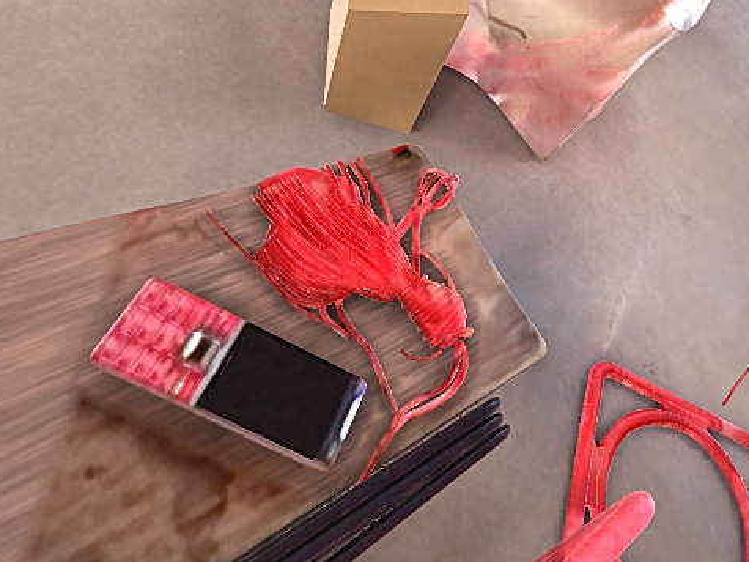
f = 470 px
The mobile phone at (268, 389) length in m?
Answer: 0.120 meters.
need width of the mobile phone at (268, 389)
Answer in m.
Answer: 0.048 meters.
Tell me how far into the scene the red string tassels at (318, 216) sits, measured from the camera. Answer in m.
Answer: 0.280 meters.
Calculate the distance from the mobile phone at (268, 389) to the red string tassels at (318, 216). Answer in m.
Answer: 0.105 meters.
